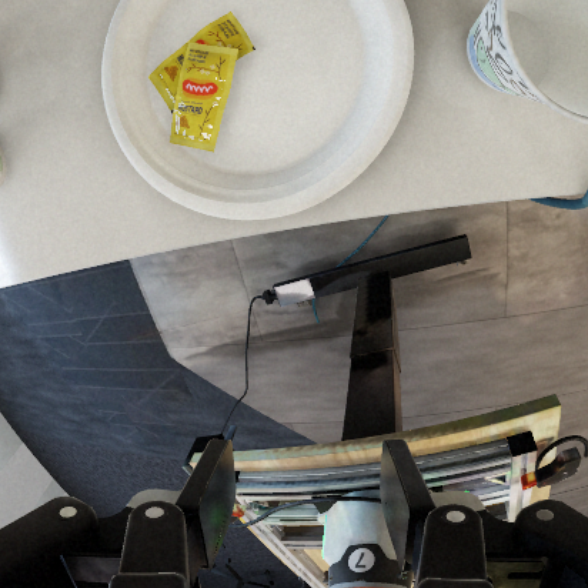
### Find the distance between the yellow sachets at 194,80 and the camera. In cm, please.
22.6 cm

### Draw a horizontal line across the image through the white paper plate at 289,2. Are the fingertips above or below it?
below

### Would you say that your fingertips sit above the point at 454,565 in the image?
yes

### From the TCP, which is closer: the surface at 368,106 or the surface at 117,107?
the surface at 368,106

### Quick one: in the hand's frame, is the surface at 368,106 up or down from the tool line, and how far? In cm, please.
16.3 cm up

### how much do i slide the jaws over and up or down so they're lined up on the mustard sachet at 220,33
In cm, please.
6.4 cm left, then 22.4 cm up

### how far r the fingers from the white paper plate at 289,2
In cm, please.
26.6 cm

